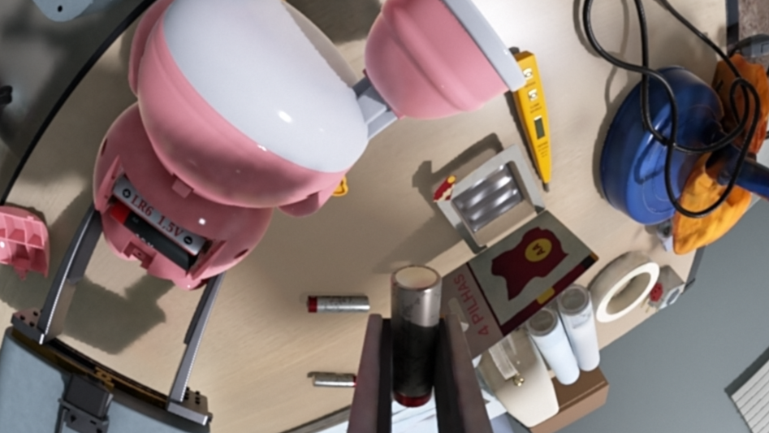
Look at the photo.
For a straight-on approach to the yellow tester, shift the end effector 83 millimetres right and 59 millimetres up.
In the left-right direction, the cream rounded block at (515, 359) is displaced from the claw by 128 millimetres right.
In the end effector frame, the vertical misalignment between the approach axis and the cream rounded block is 203 millimetres down.
